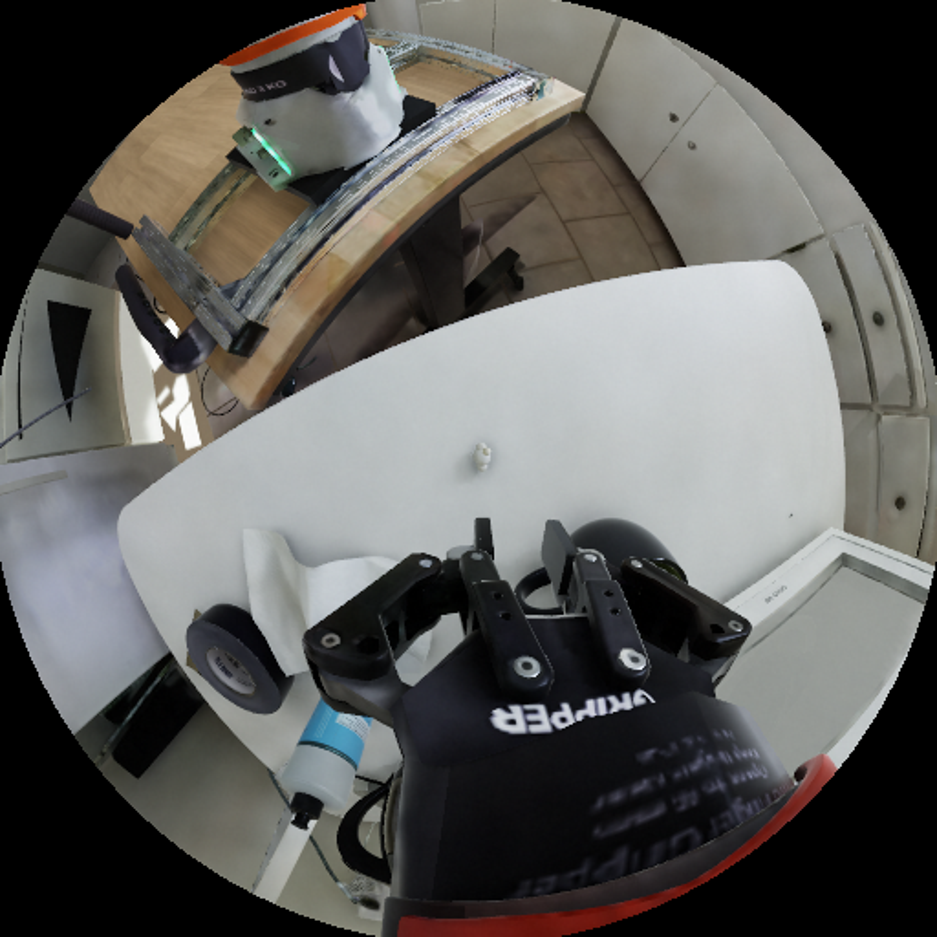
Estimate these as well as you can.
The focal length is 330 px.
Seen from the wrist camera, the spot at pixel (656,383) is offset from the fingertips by 16.3 cm right.
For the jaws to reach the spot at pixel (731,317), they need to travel 28.4 cm right, 17.7 cm up and 15.1 cm forward.
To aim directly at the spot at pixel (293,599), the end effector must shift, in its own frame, down.
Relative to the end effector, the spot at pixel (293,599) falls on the left.
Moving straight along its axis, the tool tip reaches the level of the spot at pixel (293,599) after 11.0 cm.
